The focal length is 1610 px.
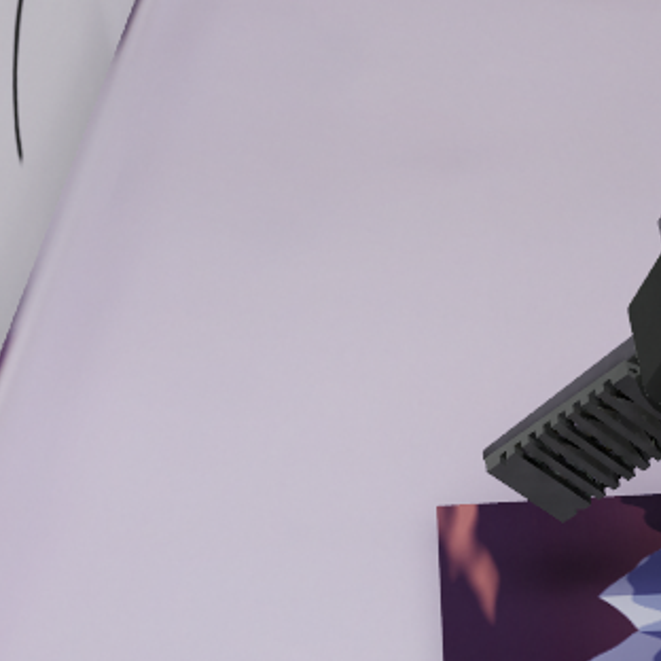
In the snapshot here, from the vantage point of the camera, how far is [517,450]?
337 mm

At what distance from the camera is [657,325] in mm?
257

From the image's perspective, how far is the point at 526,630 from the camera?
360 millimetres

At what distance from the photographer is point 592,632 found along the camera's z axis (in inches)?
14.07

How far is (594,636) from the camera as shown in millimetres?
357

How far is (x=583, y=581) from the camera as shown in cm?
36.8

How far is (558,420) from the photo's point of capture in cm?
33.0

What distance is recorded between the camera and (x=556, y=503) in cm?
34.6

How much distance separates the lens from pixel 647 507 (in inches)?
15.05
